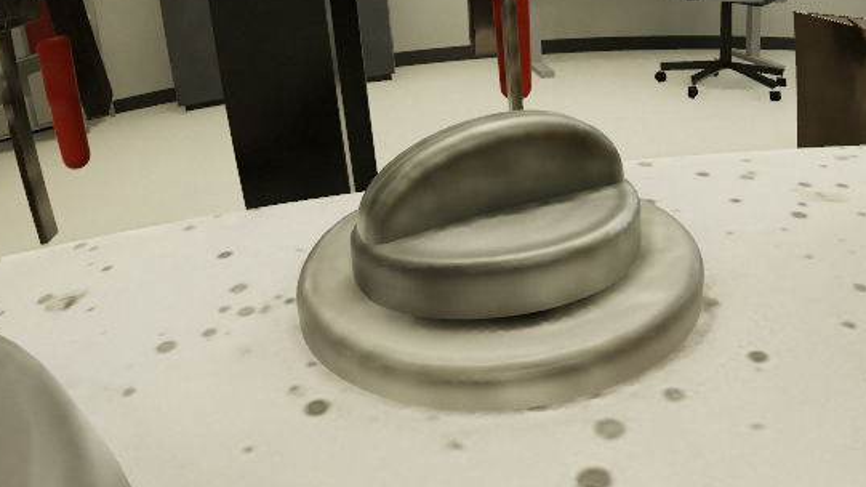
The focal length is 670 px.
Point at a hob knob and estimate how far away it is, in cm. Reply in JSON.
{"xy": [538, 225], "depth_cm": 7.5}
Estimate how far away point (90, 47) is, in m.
0.359
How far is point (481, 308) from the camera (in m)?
0.071
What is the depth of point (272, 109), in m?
0.392
